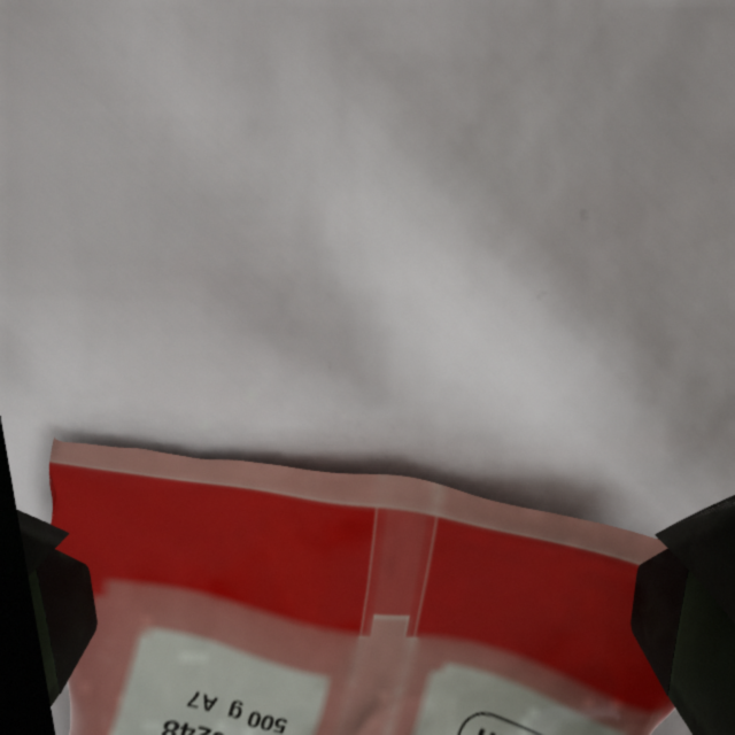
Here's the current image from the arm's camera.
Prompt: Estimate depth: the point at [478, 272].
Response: about 18.7 centimetres

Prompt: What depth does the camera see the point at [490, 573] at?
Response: about 17.2 centimetres

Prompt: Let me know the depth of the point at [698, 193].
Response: about 18.3 centimetres

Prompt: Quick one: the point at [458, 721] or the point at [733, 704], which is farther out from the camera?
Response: the point at [458, 721]

